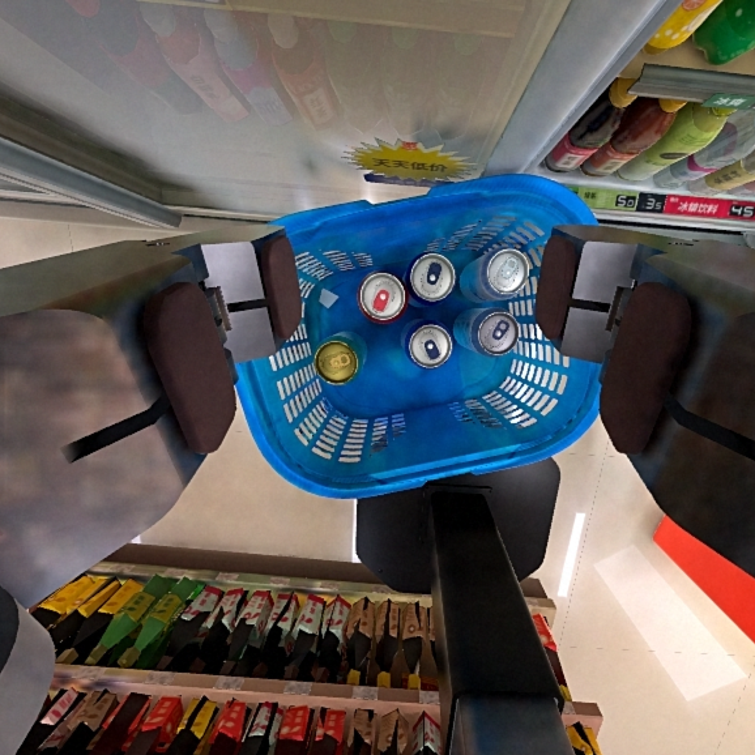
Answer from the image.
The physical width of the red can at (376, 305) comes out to 6.5 centimeters.
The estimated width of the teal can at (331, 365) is 6.7 centimeters.
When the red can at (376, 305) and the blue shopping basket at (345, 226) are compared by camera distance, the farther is the red can.
